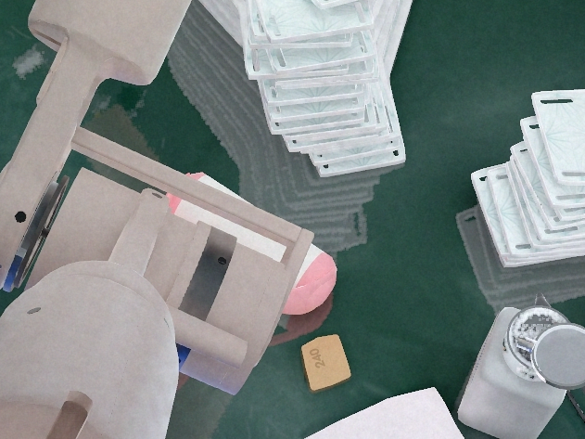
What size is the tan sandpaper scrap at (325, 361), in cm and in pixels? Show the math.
Physical size ~ 3.5 cm
Endpoints: (318, 337), (332, 385)
Apparent size = sqrt((332 - 318)**2 + (385 - 337)**2) = 50 px
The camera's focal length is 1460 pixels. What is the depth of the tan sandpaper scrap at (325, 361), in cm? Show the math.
Distance = focal length * physical size / apparent size = 1460 * 3.5 / 50 = 102.2 cm
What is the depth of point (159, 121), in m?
1.092
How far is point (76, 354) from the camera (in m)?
0.473
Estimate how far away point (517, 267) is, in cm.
104.1
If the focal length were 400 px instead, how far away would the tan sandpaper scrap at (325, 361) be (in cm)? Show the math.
Distance = focal length * physical size / apparent size = 400 * 3.5 / 50 = 28.0 cm
